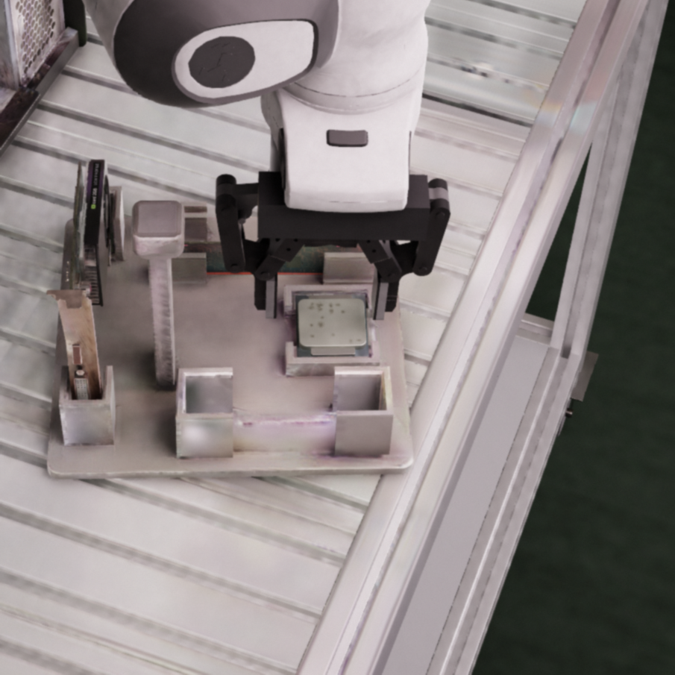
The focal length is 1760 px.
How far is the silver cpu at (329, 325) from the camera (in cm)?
113.1
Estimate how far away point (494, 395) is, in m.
1.977
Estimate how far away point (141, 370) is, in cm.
109.5
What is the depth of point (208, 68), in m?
0.839
